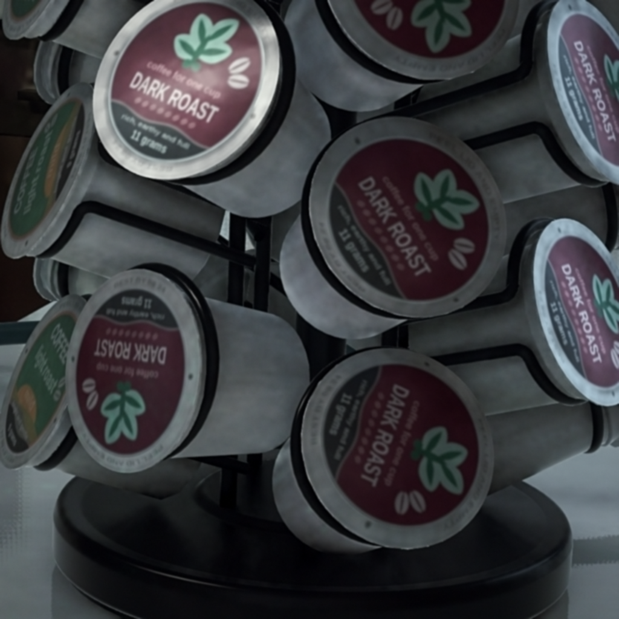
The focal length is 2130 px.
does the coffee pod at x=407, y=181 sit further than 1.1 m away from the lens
No.
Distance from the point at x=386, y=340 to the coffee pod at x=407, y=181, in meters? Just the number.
0.069
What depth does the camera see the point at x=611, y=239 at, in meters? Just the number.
0.589
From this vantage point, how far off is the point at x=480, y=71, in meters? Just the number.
0.542
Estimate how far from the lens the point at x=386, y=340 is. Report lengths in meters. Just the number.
0.568
